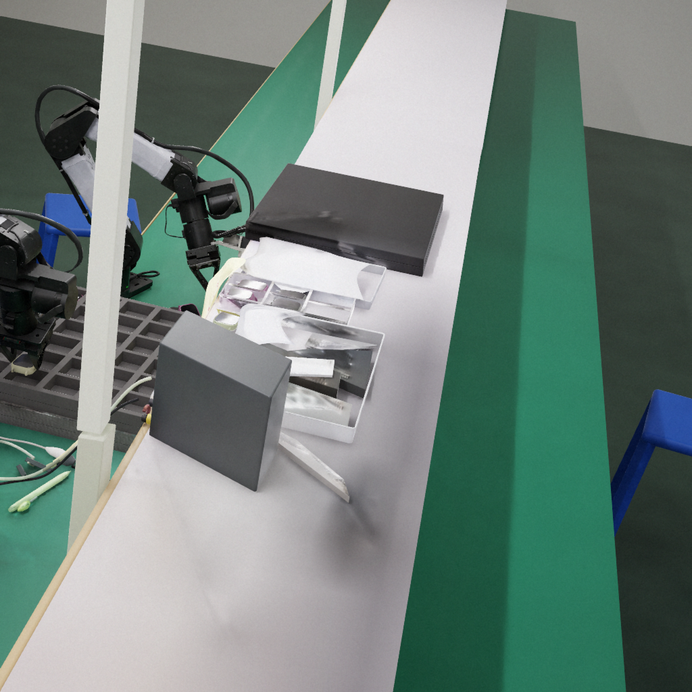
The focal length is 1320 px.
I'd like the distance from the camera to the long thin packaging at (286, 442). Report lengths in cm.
About 189 cm.
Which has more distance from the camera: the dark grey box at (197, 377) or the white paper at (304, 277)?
The white paper.
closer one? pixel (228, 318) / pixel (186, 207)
Pixel (228, 318).
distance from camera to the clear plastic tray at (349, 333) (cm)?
About 223 cm.
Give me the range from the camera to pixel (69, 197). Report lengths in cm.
About 407 cm.
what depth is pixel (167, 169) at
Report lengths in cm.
About 267 cm.
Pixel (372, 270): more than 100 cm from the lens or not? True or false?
True.
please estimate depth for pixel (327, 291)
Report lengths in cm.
About 234 cm.
